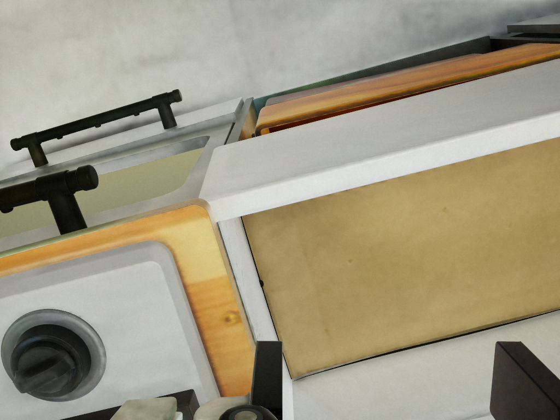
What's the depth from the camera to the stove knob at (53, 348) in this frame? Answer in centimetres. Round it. 27 cm
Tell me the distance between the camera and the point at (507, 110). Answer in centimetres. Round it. 31 cm
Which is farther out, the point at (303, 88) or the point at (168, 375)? the point at (303, 88)
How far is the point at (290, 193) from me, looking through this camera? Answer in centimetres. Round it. 29 cm
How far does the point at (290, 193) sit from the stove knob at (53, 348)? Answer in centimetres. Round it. 13 cm
